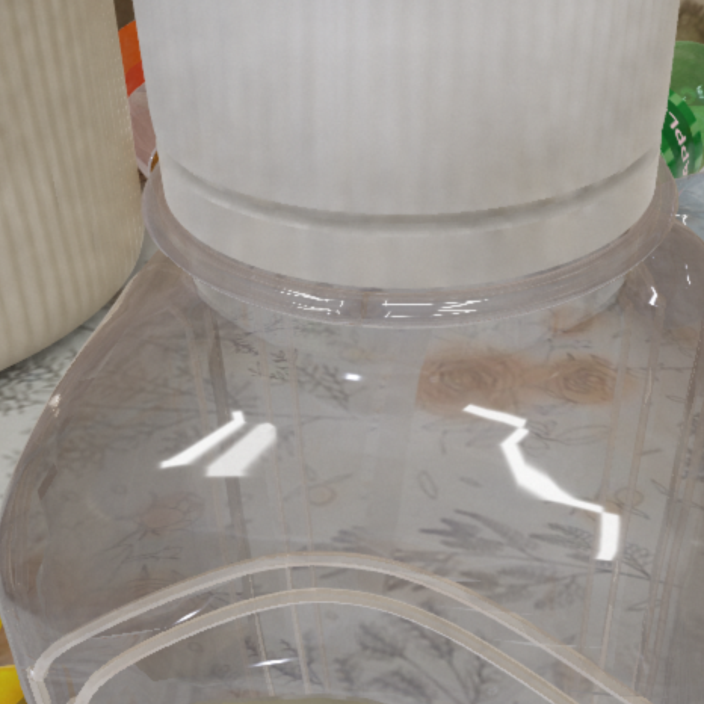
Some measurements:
* **depth reading for point <38, 97>:** 13.8 in.
* **point <179, 191> depth value:** 2.5 in.
* **point <55, 328>/point <265, 50> closer to camera:** Point <265, 50>.
* **depth of point <662, 98>:** 2.4 in.
* **point <26, 169> depth estimate:** 14.0 in.
* **point <662, 98> / point <372, 30> distance:** 0.8 in.
* **point <372, 30> depth from viewpoint:** 2.0 in.
* **real distance point <38, 97> to point <265, 50>:** 12.7 in.
